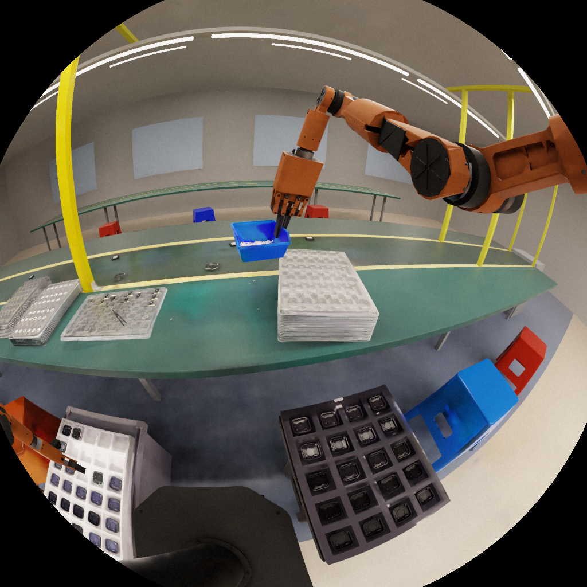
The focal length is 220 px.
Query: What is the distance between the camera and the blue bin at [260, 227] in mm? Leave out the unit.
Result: 552
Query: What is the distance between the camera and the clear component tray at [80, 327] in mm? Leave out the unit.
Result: 426
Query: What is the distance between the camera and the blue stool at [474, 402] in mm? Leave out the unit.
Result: 598
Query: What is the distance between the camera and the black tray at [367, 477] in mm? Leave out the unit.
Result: 389
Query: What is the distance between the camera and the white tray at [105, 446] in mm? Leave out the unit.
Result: 437
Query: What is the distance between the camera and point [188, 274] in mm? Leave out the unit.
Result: 729
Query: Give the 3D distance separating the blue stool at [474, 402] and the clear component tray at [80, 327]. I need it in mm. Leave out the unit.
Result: 1398
